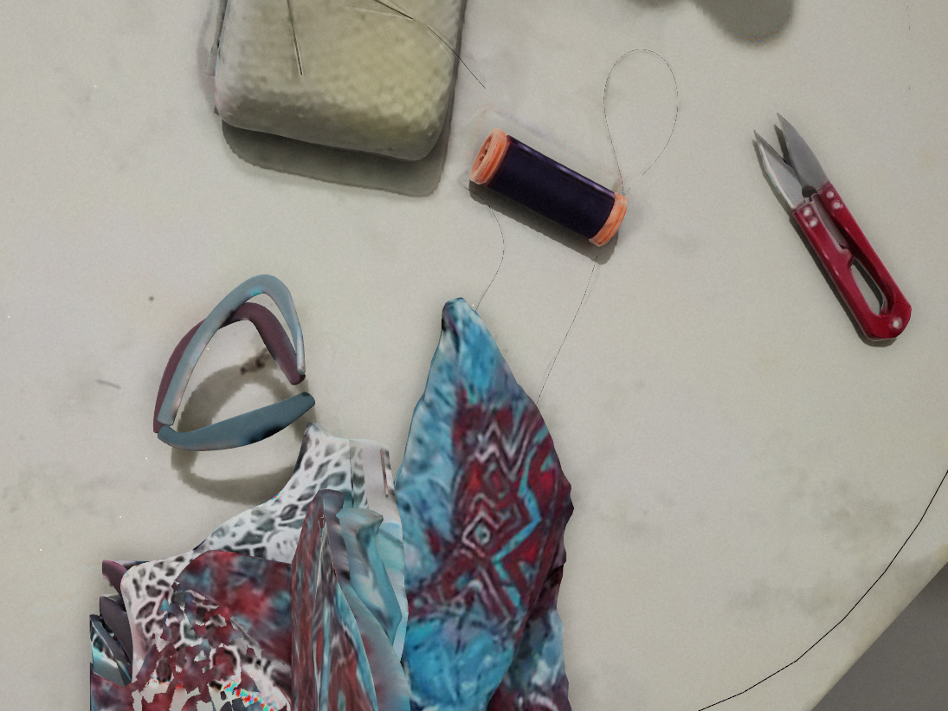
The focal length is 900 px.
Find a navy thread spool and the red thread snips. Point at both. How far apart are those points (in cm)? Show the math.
Navy thread spool: pixel (532, 177), depth ≈ 32.6 cm
Red thread snips: pixel (831, 232), depth ≈ 37.6 cm
Gap in the image plane ≈ 13.3 cm
Depth gap = 37.6 - 32.6 = 5.0 cm
Distance = √(gap in the image plane² + depth gap²) = √(13.3² + 5.0²) = 14.2 cm
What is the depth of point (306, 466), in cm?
29.1
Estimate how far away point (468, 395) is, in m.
0.32
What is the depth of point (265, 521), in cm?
28.1
